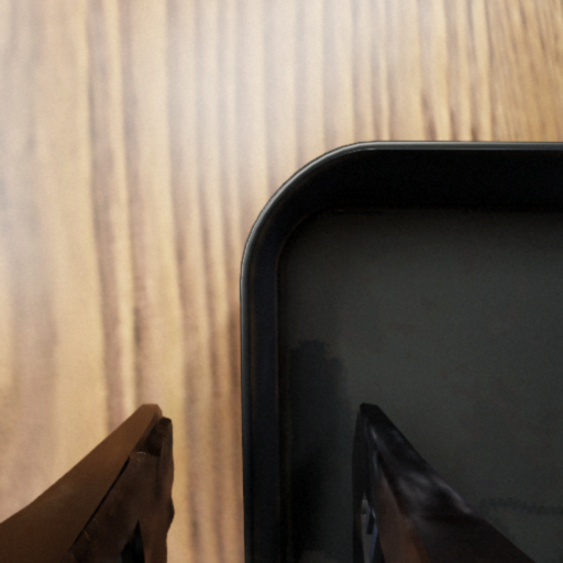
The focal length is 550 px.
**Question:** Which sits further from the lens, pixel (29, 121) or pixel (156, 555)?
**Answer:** pixel (29, 121)

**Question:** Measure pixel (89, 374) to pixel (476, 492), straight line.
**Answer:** 96 mm

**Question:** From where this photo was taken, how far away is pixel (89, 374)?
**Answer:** 134 mm

